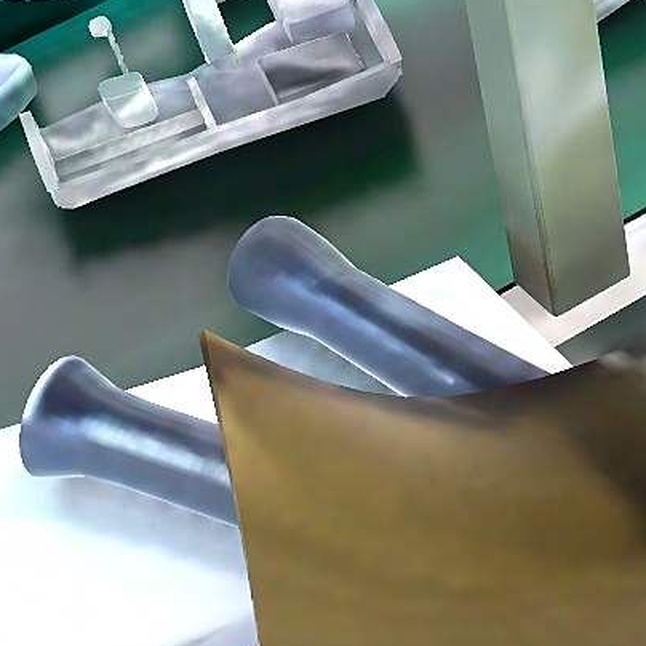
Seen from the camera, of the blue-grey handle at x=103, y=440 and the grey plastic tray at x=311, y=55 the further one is the grey plastic tray.
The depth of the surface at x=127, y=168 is 1.49 m.
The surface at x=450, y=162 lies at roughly 1.49 m from the camera.
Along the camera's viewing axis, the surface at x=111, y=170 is 1.49 m out.
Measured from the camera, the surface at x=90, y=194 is 1.50 m away.
